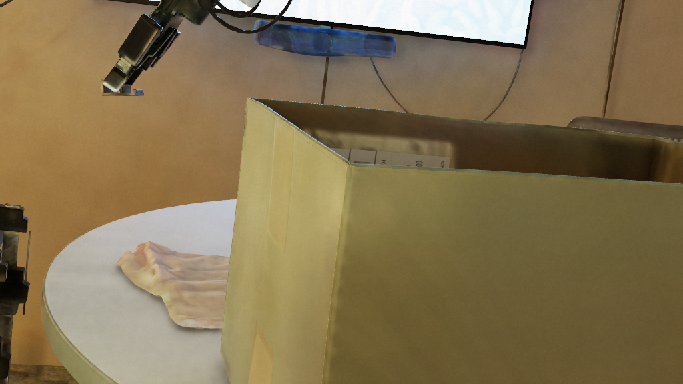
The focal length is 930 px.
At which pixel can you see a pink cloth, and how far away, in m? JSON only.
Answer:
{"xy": [183, 287], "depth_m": 1.103}

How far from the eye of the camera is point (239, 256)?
864mm

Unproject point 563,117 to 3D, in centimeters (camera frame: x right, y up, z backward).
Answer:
(67.7, 22.7, -282.9)

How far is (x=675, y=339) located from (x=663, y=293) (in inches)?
1.40

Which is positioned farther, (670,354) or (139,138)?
(139,138)

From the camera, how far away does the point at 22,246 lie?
2587mm

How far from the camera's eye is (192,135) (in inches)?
103.11

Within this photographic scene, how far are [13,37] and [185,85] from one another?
1.539 ft

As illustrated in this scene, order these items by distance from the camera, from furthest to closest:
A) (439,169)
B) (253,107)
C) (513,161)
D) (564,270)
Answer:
(513,161) → (253,107) → (564,270) → (439,169)

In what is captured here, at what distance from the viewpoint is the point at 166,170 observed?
2624 millimetres

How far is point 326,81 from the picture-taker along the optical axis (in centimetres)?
266.7

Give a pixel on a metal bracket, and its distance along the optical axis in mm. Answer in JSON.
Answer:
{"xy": [106, 91], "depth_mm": 1134}

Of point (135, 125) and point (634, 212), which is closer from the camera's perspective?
point (634, 212)

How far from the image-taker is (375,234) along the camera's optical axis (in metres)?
0.552

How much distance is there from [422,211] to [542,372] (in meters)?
0.141

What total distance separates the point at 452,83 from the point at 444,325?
2.216 m

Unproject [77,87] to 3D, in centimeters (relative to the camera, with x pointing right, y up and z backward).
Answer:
(-72.2, 28.7, -253.2)

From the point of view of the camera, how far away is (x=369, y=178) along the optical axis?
54.5 cm

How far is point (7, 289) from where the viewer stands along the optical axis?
1.181 m
